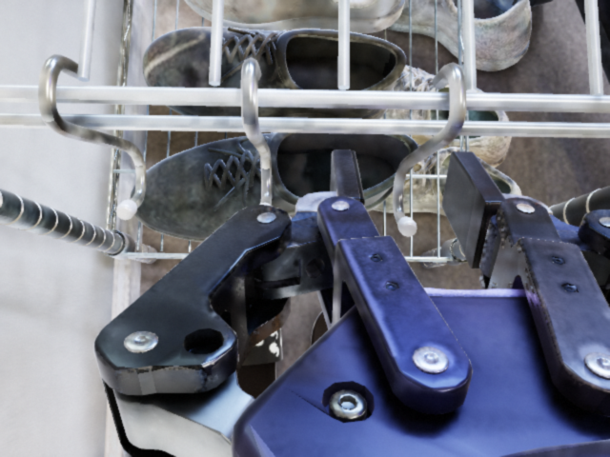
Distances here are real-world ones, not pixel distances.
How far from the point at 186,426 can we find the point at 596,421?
6.3cm

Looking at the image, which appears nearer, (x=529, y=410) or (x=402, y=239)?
(x=529, y=410)

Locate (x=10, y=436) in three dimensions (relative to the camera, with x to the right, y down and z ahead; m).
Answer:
(-0.232, 0.164, 0.393)

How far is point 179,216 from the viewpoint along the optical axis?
1.605 ft

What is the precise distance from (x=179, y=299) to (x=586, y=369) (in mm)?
68

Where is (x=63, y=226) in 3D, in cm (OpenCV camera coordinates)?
(-19.4, -0.2, 39.9)

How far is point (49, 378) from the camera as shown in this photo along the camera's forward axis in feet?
1.487

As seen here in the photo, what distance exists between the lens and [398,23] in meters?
0.716

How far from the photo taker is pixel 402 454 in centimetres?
6.9

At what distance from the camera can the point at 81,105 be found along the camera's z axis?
0.523 meters

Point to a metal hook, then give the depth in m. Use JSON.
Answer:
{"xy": [454, 72], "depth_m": 0.113}

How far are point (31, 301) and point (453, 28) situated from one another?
2.011 feet

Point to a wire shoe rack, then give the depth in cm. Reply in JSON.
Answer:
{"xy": [505, 103], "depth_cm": 11.6}

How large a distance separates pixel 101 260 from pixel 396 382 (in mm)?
559

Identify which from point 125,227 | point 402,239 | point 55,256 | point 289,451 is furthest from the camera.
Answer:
point 402,239

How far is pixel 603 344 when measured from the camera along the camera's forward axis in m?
0.079

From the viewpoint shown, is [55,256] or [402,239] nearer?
[55,256]

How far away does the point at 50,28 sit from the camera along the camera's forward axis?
1.505 feet

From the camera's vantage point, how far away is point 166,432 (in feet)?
0.274
